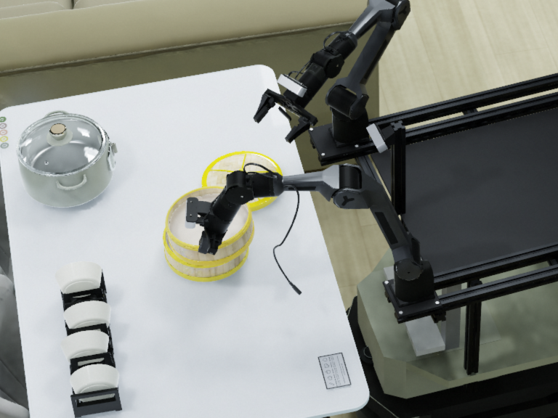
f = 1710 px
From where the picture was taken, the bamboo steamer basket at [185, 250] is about 13.5 feet away.
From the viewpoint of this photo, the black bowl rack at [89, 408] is 13.0 feet away.
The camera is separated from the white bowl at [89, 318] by 13.3 feet.
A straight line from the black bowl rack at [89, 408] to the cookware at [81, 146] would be 2.5 feet long.
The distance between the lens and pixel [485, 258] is 14.1 feet.
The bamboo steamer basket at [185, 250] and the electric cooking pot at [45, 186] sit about 1.6 feet from each other.
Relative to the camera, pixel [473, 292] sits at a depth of 13.8 feet.
